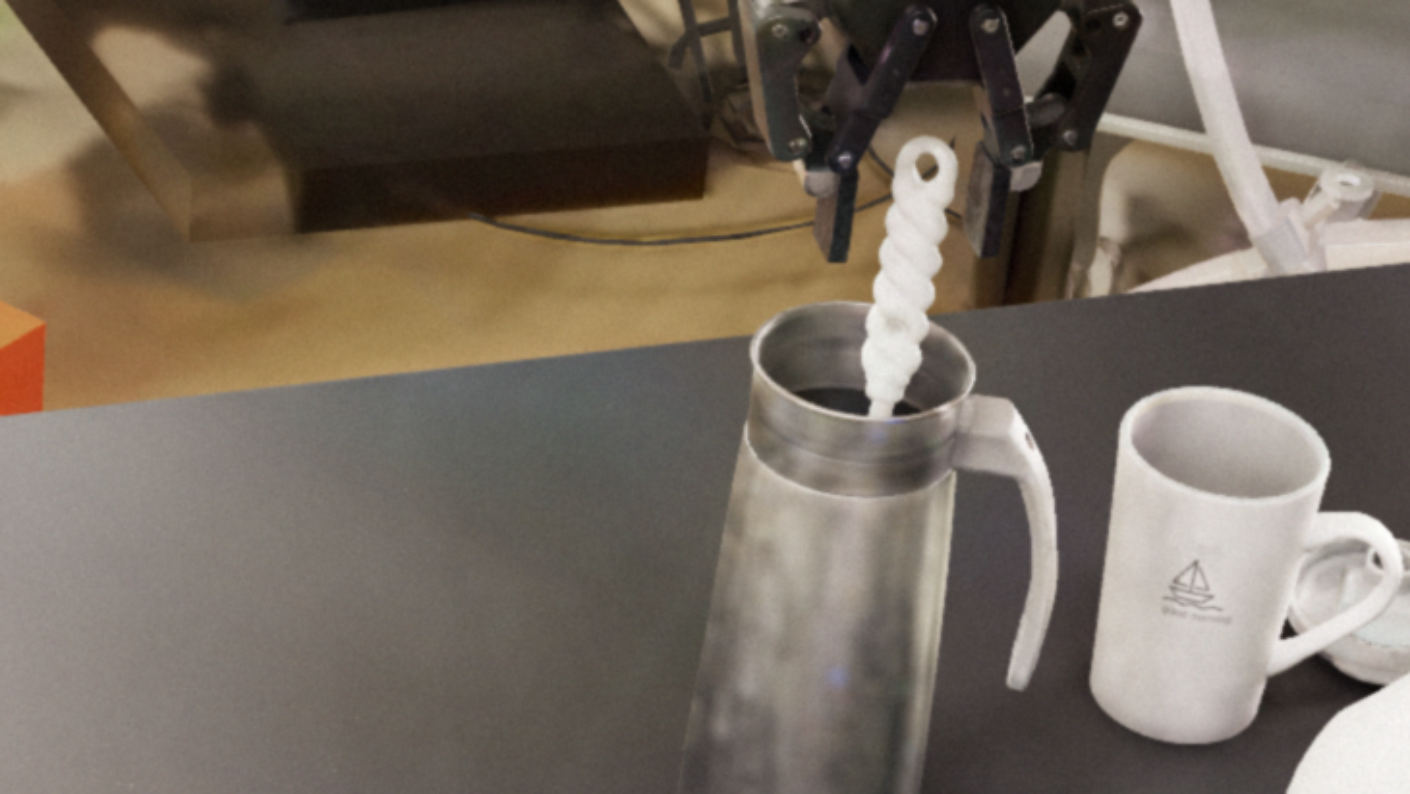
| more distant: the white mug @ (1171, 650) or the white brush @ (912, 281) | white mug |
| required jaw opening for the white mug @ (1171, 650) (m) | 0.12 |
